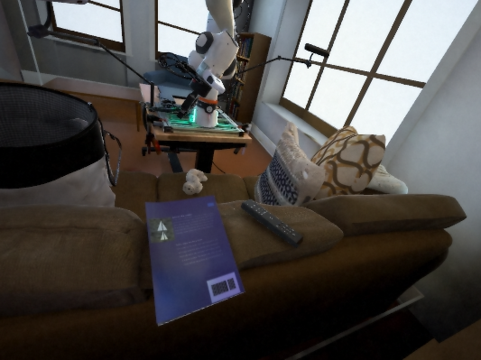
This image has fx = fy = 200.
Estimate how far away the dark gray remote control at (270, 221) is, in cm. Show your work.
Physical size ~ 18.0 cm
Edge pixels: (244, 202), (301, 243)
Size in the image = sqrt((301 - 244)**2 + (243 - 202)**2) = 70 px
Distance = focal length * physical size / size in the image = 200 * 18.0 / 70 = 51.4 cm
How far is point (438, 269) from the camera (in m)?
1.259
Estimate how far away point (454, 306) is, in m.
1.188
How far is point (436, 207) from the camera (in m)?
0.791
